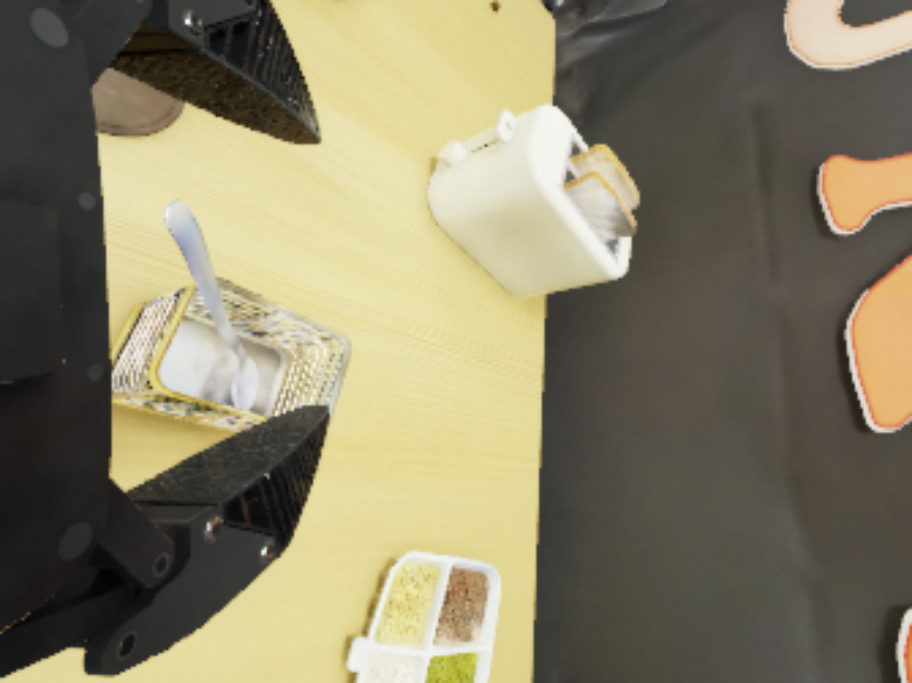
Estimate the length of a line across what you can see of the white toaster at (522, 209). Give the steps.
True size ≈ 22.5 cm
Opposite edges: (484, 131), (562, 290)
Size in the image = √((562 - 484)² + (290 - 131)²) = 177 px
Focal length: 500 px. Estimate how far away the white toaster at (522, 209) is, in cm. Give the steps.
Distance from the camera = focal length × true size / size in the image = 500 × 22.5 / 177 = 63.6 cm
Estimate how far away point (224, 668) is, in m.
0.360
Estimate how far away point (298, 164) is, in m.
0.477
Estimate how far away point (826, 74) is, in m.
0.743
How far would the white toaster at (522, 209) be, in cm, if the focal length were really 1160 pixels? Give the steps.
Distance from the camera = focal length × true size / size in the image = 1160 × 22.5 / 177 = 147.5 cm
